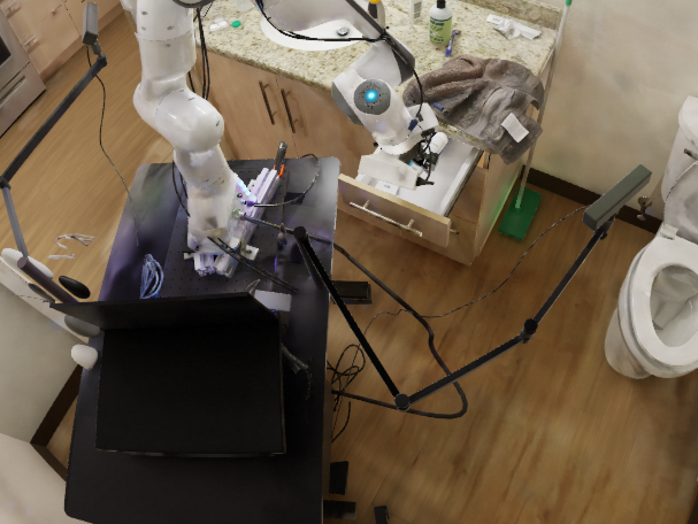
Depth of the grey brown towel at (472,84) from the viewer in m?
1.21

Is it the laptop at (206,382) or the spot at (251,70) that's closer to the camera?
laptop at (206,382)

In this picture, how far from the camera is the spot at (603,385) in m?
1.67

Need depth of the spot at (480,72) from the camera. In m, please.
1.21

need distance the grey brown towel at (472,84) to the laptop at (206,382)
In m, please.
0.94

